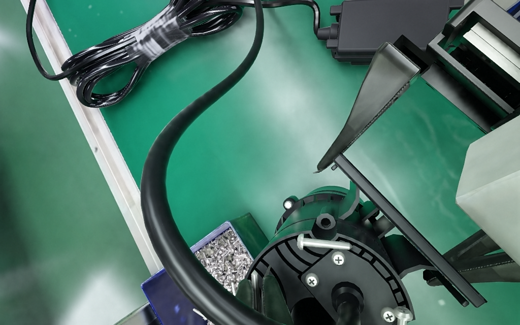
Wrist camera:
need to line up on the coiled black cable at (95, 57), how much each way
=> left by 6.9 inches, up by 1.6 inches
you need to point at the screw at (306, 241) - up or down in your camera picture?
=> up
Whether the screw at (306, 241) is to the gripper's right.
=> yes
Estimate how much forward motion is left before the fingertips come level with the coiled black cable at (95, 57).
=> 10.1 inches
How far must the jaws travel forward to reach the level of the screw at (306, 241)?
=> 0.4 inches
